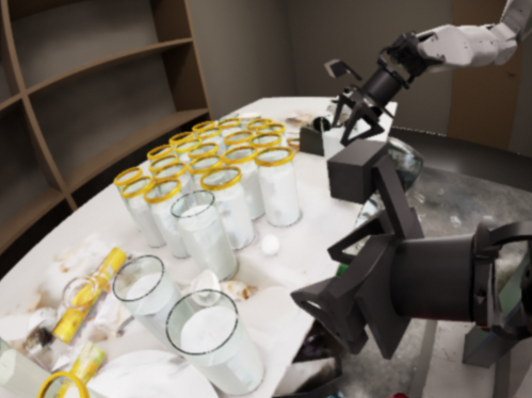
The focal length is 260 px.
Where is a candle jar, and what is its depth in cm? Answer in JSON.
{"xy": [205, 245], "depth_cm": 37.5}
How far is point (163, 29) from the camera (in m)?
1.275
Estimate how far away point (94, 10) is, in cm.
88.0
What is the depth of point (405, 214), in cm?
14.5
